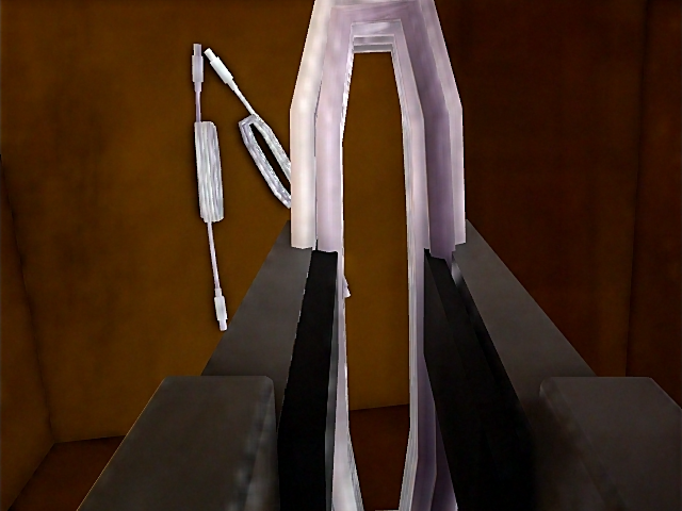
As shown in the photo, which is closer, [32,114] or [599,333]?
[32,114]

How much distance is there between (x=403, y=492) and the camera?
8.2 cm

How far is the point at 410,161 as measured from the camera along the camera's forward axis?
7.5cm

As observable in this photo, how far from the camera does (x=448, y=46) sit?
0.455 metres

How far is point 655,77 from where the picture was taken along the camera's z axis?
18.14 inches

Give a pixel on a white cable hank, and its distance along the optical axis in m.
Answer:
(208, 129), 0.431 m

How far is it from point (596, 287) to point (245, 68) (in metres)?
0.337

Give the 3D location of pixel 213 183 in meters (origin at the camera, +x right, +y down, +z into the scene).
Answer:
(-0.092, -0.052, 0.435)

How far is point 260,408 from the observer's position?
0.108 feet

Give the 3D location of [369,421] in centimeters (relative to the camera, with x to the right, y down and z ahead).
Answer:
(2.3, 13.4, 48.4)

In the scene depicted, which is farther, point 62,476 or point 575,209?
point 575,209

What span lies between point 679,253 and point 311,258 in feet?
1.497

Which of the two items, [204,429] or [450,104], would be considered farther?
[450,104]

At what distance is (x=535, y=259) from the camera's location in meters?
0.496

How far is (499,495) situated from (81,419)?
19.94 inches

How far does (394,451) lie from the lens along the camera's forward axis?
43.5cm

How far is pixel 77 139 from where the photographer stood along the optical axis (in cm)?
43.8

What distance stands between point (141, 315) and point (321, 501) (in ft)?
1.502
